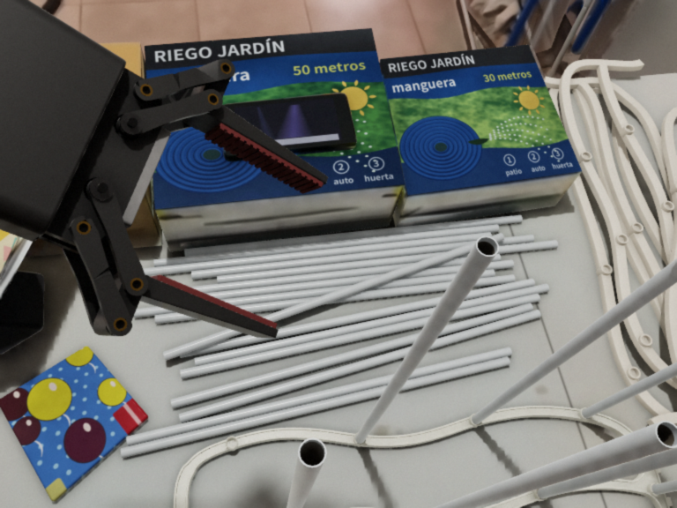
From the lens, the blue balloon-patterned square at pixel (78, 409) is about 695mm away.
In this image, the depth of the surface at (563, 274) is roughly 853mm.
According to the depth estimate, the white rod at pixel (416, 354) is 411mm from the camera.
